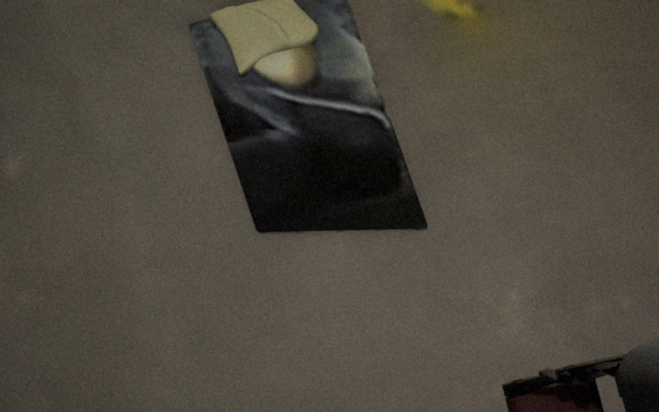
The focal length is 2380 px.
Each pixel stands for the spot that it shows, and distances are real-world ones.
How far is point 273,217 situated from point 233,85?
0.07 m

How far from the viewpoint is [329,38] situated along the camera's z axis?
1078 millimetres

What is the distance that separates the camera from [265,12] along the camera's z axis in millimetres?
1075

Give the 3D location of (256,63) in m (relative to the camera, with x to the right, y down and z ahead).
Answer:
(-0.033, -0.064, 1.068)

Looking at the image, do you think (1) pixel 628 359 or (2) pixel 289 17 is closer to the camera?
(1) pixel 628 359

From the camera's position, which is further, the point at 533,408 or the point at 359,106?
the point at 359,106

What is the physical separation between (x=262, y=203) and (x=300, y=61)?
0.240ft

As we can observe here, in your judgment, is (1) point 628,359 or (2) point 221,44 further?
(2) point 221,44

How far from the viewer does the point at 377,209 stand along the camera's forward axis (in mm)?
1032

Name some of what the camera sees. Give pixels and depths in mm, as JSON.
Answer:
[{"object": "beige putty blob", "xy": [251, 43], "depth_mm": 1069}, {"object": "dark rectangular panel", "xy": [299, 105], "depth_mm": 1060}]

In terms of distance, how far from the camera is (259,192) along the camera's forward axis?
1039 mm

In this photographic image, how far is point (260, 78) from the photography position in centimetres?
106.7

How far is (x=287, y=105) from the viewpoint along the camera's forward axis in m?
1.06

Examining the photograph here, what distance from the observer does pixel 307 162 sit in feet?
3.43

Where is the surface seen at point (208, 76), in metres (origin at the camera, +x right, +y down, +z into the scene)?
(-0.054, -0.058, 1.070)

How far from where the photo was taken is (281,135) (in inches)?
41.45

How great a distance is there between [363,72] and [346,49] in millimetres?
15
